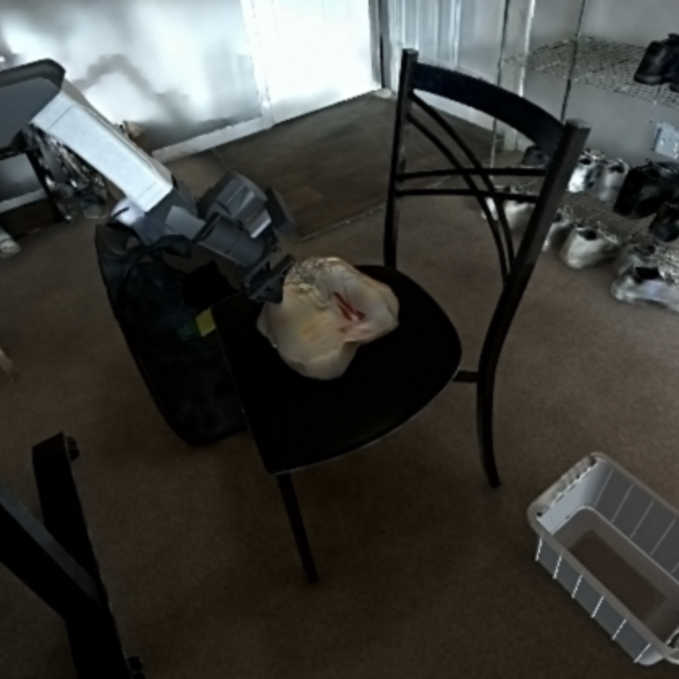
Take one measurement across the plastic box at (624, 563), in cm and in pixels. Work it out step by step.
Physical size ≈ 25.7 cm
Edges: (588, 610), (670, 505)
Size in the image = sqrt((670 - 588)^2 + (610 - 505)^2) = 133 px
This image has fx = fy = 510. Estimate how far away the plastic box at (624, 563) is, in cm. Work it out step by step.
Depth = focal length * physical size / size in the image = 510 * 25.7 / 133 = 98.5 cm
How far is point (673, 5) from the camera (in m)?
1.74
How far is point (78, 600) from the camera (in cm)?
96.3
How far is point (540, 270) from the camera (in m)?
1.83
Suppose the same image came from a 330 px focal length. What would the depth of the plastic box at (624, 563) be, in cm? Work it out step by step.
Depth = focal length * physical size / size in the image = 330 * 25.7 / 133 = 63.8 cm
